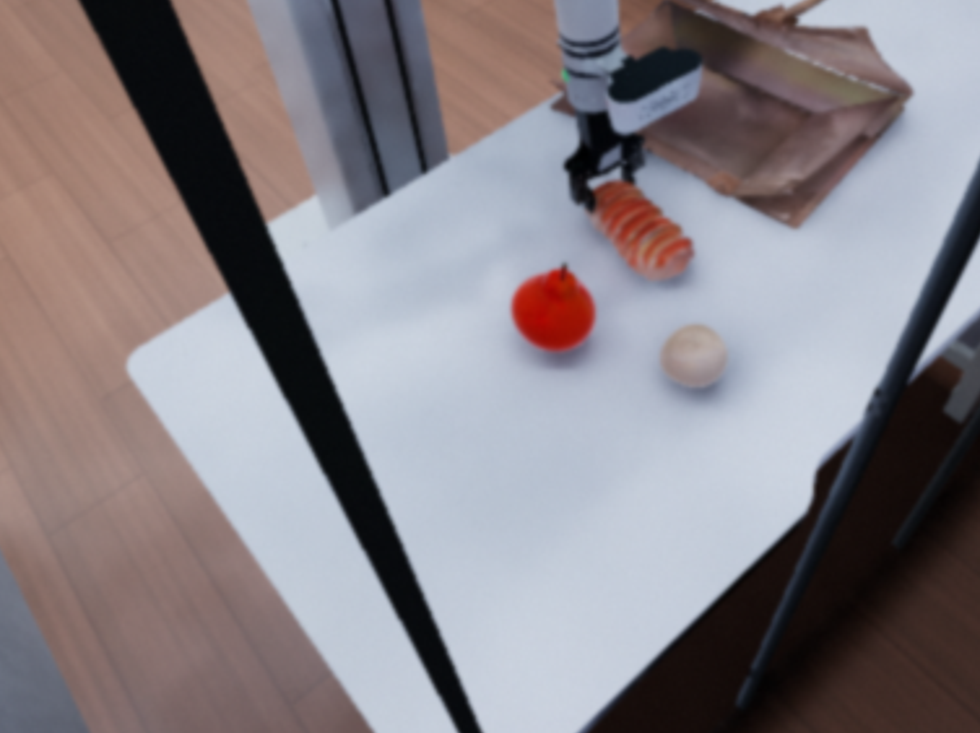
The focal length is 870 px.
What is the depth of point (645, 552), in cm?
75.9
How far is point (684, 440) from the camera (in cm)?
82.4
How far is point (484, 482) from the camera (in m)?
0.81
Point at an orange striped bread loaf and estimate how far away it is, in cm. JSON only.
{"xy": [617, 201], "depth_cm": 96.3}
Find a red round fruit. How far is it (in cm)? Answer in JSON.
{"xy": [536, 318], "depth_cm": 85.6}
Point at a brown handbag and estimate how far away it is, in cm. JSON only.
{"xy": [773, 139], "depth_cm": 107.2}
